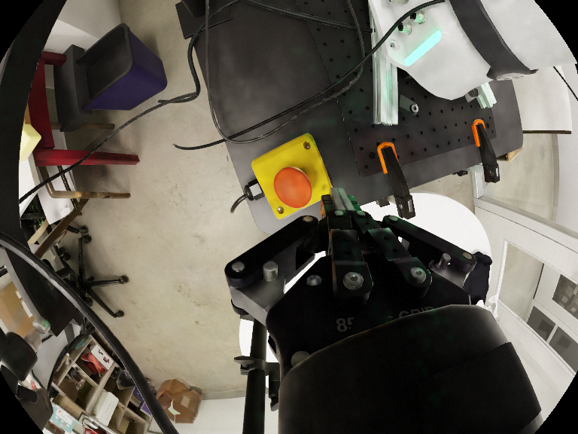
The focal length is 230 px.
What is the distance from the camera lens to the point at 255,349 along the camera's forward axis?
388mm

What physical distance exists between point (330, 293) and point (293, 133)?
24.4 cm

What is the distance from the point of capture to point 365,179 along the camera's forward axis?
301mm

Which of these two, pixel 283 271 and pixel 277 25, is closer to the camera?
pixel 283 271

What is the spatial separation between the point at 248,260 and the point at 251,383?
0.347m

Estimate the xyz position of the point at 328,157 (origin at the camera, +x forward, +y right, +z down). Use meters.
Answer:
(0.291, 0.053, -0.080)

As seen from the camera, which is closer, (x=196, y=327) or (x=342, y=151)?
(x=342, y=151)

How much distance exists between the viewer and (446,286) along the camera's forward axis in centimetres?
7.4

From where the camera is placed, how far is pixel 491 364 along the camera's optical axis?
0.074 feet

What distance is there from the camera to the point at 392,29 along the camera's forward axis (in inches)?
6.20

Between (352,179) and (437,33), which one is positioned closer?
(437,33)

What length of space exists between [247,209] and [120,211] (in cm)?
83.2

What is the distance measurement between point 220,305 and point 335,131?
1370mm

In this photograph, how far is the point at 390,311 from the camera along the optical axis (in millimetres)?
68

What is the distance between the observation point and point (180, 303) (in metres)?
1.335

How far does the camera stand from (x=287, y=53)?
9.74 inches

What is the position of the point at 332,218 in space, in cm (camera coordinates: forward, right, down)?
(11.9, 2.3, 0.1)
